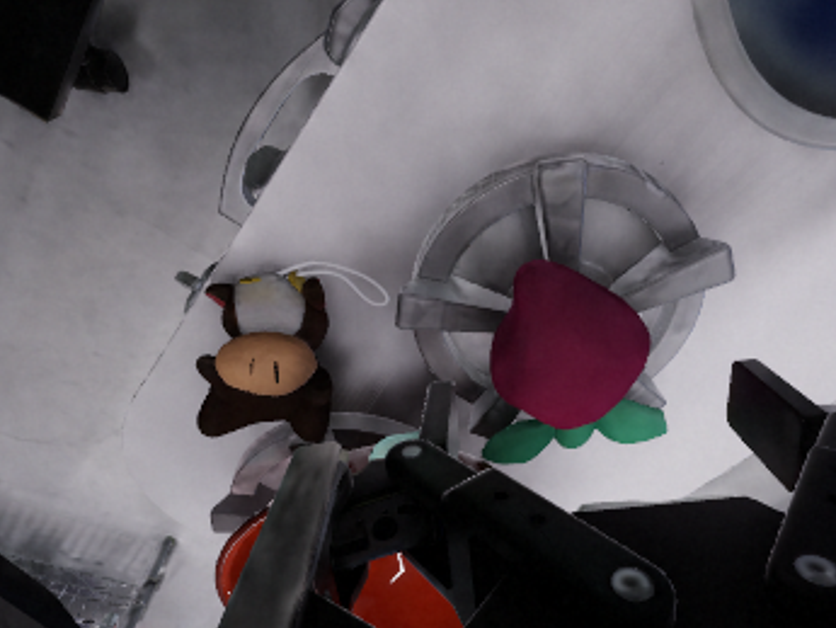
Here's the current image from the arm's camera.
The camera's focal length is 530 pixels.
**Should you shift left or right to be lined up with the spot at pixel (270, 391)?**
left

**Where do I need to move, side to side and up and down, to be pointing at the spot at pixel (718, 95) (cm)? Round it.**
5 to the right and 9 up

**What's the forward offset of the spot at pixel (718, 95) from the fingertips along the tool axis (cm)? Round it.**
6

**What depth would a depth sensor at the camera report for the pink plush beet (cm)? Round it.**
19

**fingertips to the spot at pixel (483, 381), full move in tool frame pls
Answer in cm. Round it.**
3 to the left, 4 down and 8 forward

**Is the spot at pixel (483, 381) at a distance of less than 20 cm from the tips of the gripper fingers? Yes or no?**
yes

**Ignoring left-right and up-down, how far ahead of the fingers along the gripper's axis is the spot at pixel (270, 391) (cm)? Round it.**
4

